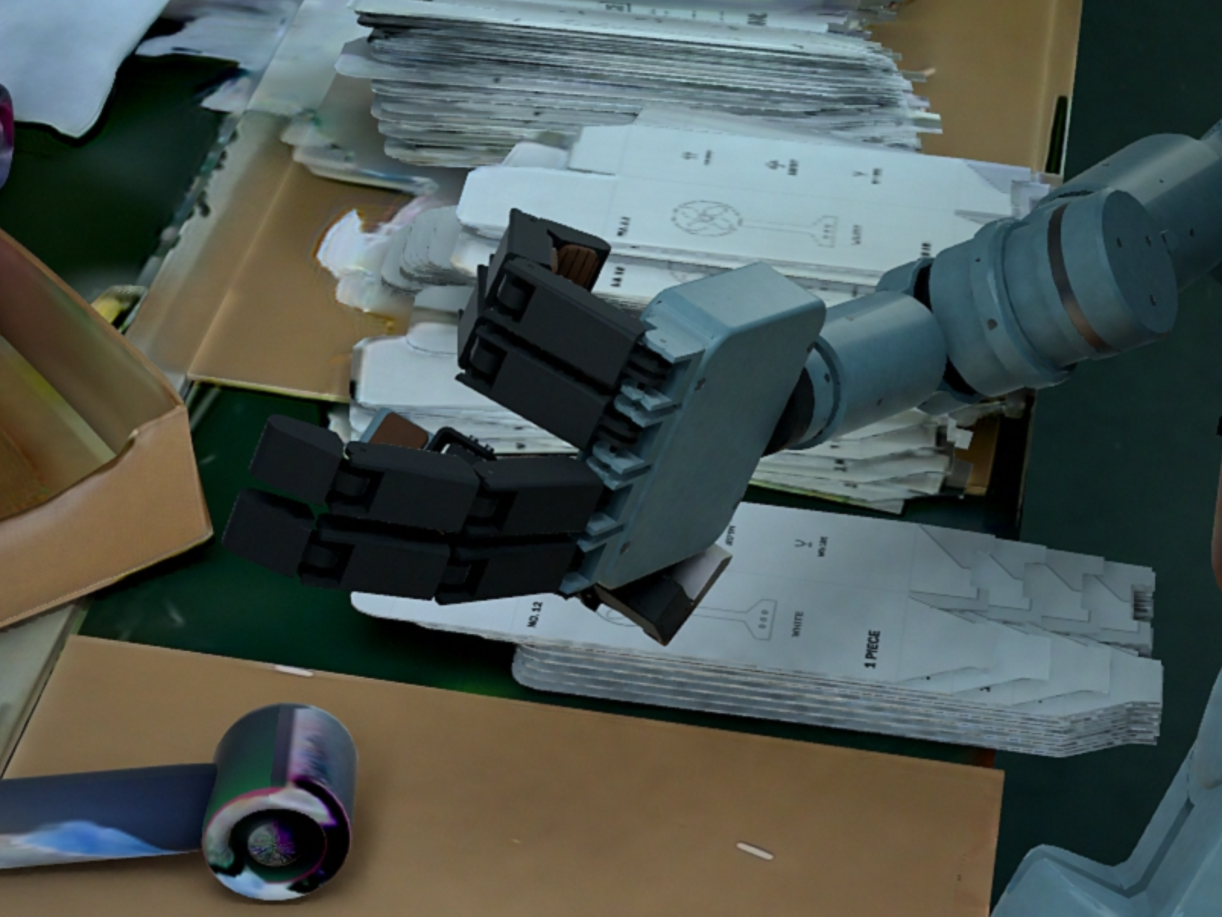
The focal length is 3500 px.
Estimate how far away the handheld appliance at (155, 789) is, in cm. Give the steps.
True span ≈ 13.7 cm
Edge pixels: (16, 777), (353, 807)
Span in pixels = √((353 - 16)² + (807 - 777)²) = 338 px
Depth = focal length × true span / span in pixels = 3500 × 13.7 / 338 = 141.9 cm
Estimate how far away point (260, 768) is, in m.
1.35
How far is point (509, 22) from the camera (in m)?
1.74
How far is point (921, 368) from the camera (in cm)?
134.9
